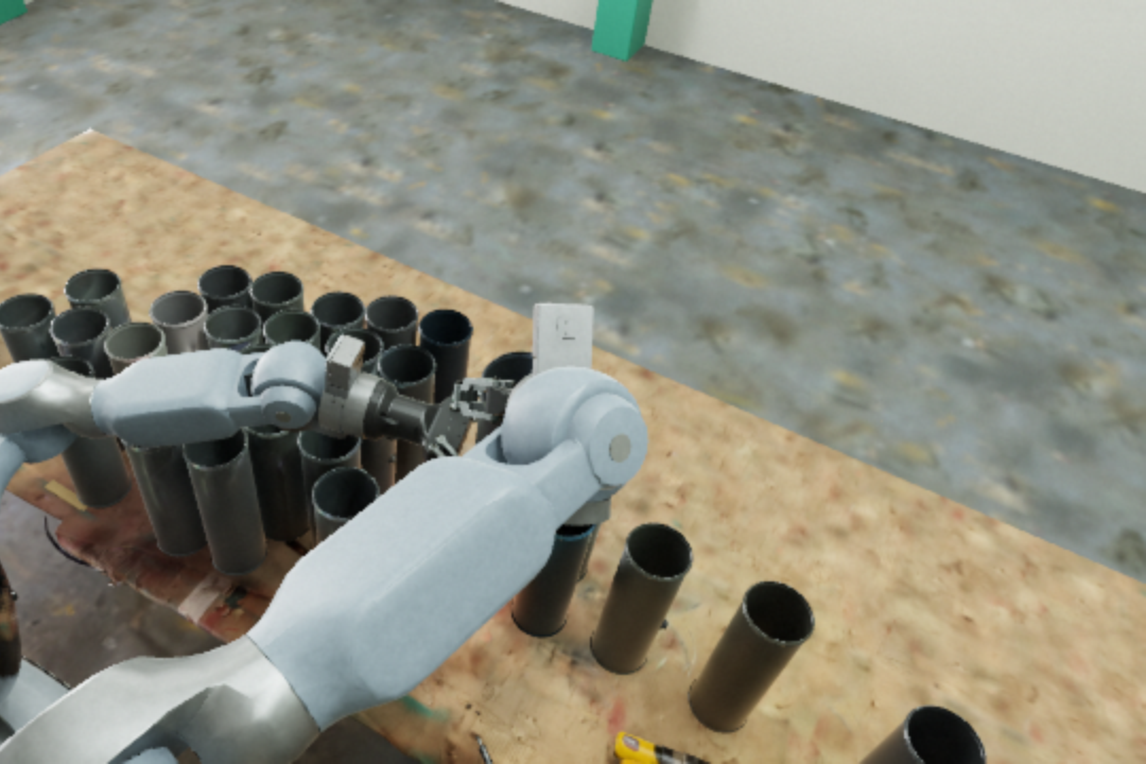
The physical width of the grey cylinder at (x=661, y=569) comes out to 81mm.
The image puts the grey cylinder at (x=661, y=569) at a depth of 1187mm.
